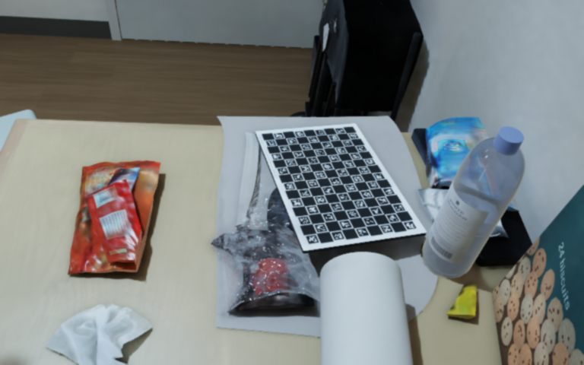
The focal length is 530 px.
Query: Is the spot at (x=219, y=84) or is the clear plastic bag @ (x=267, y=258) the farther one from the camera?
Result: the spot at (x=219, y=84)
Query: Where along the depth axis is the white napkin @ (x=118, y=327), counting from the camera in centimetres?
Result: 69.6 cm
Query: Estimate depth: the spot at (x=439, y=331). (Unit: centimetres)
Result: 74.9 cm
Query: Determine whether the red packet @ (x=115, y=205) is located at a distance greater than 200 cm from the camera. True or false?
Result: false
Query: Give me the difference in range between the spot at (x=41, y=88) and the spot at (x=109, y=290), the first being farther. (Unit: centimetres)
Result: 140.9 cm
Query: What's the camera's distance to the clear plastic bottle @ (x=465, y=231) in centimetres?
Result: 72.1 cm
